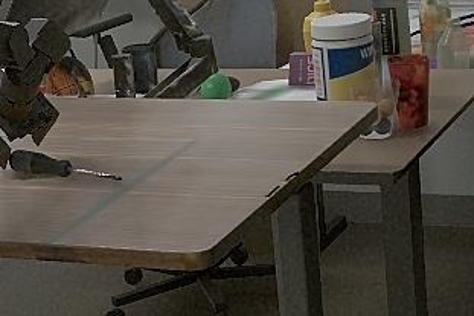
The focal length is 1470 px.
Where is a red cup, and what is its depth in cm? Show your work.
Pixel: (410, 96)
Endpoints: (408, 53), (408, 127)
Apparent span = 127 - 53 = 74 px
True span ≈ 14.3 cm
Depth = focal length * true span / apparent span = 1470 * 14.3 / 74 = 284.1 cm
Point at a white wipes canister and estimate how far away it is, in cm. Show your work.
Pixel: (348, 40)
Endpoints: (312, 60), (374, 54)
Apparent span = sqrt((374 - 312)^2 + (60 - 54)^2) = 62 px
True span ≈ 11.9 cm
Depth = focal length * true span / apparent span = 1470 * 11.9 / 62 = 282.1 cm
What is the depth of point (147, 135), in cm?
241.2
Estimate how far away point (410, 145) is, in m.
2.674
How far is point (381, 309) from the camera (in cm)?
387.9
